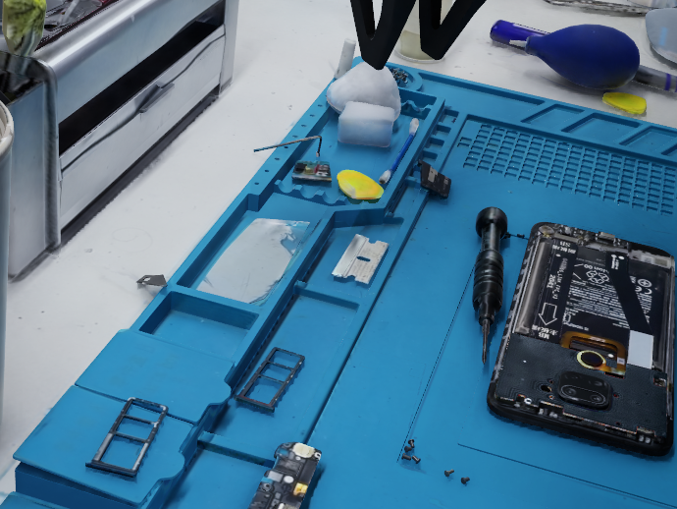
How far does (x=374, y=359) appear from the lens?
458mm

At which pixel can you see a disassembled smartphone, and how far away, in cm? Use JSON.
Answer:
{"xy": [560, 364], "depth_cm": 45.5}

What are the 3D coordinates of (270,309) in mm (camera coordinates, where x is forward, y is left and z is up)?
(463, 29, -23)

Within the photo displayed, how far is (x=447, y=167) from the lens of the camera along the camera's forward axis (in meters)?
0.61

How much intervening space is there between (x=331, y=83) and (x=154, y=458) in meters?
0.34

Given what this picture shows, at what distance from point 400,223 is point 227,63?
0.18 meters

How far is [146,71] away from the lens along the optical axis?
1.881ft

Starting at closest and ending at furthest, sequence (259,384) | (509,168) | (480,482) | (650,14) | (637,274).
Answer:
(480,482)
(259,384)
(637,274)
(509,168)
(650,14)

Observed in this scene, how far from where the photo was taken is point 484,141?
25.45 inches

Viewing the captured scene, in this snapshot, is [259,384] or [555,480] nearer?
[555,480]

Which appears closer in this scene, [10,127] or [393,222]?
[10,127]

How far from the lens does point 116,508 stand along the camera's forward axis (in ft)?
1.19

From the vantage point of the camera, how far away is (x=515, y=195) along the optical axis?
1.952 ft

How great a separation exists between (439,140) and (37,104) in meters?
0.26

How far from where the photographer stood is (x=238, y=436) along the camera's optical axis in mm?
408

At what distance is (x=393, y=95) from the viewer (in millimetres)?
637

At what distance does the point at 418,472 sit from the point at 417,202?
7.72 inches

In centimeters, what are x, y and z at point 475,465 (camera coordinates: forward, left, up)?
(41.1, -5.2, -7.9)

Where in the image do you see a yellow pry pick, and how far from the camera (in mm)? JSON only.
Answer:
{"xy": [360, 191], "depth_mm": 570}

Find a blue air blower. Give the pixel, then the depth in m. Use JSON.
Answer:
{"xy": [606, 55], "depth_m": 0.711}

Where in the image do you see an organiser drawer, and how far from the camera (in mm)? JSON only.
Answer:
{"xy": [160, 112], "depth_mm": 573}
